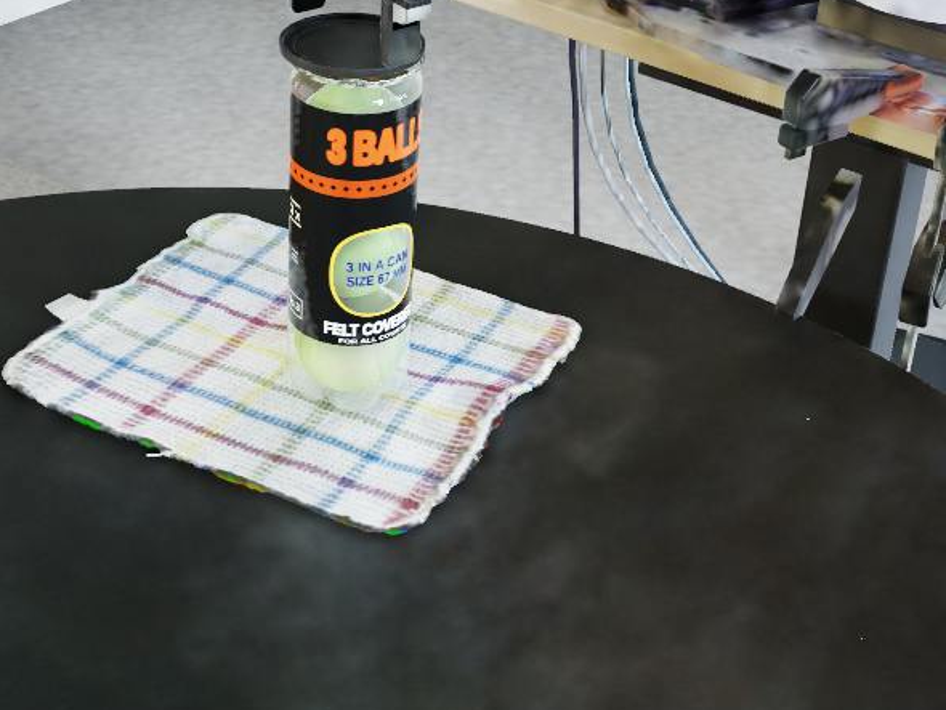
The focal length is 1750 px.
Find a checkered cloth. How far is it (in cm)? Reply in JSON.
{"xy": [207, 318], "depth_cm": 112.6}
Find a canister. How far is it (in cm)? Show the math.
Pixel: (350, 319)
Edges: (288, 231), (415, 233)
Size in the image = √((415 − 288)² + (233 − 231)²) = 127 px
Physical size ≈ 7.2 cm
Distance from the camera = focal length × physical size / size in the image = 1750 × 7.2 / 127 = 99.2 cm
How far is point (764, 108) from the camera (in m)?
1.280
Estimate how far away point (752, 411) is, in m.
1.054
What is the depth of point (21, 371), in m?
1.068
